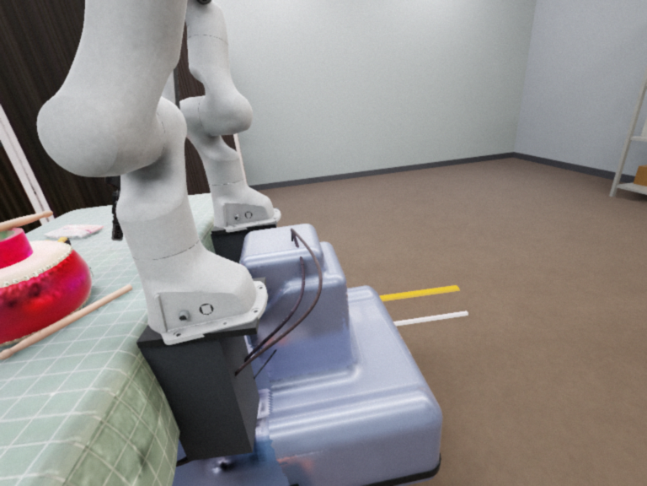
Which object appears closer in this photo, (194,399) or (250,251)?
(194,399)

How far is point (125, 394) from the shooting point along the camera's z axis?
0.49 meters

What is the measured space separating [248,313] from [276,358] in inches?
12.78

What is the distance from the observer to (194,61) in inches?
33.96

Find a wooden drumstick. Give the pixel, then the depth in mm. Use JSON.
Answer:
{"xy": [117, 293], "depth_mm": 690}

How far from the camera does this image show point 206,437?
66.5 centimetres

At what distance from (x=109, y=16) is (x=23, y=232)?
476 mm

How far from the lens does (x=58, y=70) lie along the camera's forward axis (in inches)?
58.33

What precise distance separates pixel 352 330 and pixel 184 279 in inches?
26.01

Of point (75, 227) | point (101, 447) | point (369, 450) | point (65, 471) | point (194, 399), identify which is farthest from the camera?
point (75, 227)

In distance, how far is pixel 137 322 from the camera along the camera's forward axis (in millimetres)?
605

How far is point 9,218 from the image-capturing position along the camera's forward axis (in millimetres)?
1446

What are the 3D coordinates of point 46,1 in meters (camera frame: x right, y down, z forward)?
(-1.222, -1.066, 1.398)

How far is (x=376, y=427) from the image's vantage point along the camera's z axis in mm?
750

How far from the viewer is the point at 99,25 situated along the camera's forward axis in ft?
1.24

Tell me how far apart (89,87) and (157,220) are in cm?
18.9

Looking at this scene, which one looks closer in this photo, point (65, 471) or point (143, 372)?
point (65, 471)

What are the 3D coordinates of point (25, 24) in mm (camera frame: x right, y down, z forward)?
(-1300, -951, 1382)
